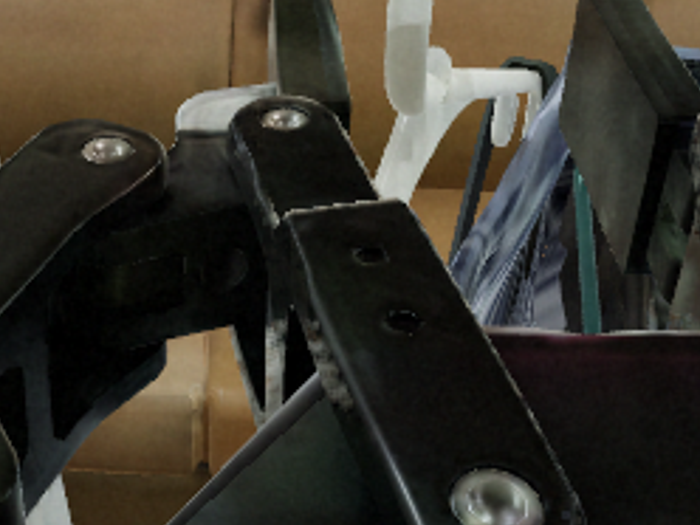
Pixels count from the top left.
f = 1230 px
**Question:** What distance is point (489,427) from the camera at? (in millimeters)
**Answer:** 84mm

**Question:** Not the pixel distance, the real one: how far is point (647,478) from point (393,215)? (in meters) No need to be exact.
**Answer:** 0.03m

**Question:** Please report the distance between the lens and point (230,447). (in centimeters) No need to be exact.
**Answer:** 152cm

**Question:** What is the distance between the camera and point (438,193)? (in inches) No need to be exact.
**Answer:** 75in

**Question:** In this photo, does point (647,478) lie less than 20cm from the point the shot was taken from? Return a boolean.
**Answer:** True

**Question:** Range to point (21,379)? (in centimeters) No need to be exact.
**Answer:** 11cm

